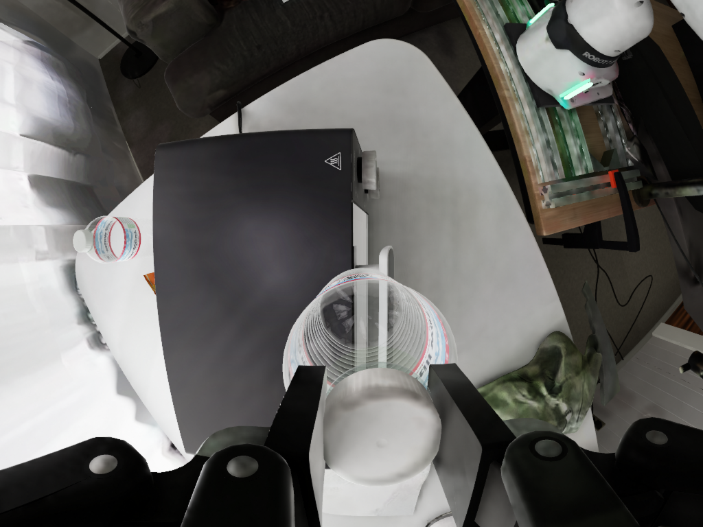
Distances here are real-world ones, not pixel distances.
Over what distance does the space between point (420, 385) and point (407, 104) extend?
1.620 ft

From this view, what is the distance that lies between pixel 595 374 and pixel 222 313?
673 mm

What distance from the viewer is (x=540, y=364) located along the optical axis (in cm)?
49.9

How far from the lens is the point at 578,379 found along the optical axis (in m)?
0.484

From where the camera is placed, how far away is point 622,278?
125.9 cm

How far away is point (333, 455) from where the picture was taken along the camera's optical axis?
0.061m

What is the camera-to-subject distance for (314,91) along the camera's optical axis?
464mm

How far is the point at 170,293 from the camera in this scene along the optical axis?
28.4 cm

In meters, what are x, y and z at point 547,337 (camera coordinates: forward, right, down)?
(0.497, 0.353, 0.134)

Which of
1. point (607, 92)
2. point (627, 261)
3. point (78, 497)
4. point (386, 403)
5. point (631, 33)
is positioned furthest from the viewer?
point (627, 261)

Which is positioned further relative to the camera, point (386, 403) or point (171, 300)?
point (171, 300)

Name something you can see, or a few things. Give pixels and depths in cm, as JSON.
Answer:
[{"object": "green cloth", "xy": [568, 388], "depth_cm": 47.7}, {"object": "clear water bottle", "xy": [112, 241], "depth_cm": 32.3}]

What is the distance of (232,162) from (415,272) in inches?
12.62

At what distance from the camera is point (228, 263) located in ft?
0.925

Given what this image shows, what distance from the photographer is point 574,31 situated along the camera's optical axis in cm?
27.9

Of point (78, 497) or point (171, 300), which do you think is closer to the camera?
point (78, 497)

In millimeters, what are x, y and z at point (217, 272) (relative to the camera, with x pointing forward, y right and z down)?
(282, -125, 9)

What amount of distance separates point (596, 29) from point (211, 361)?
605 millimetres
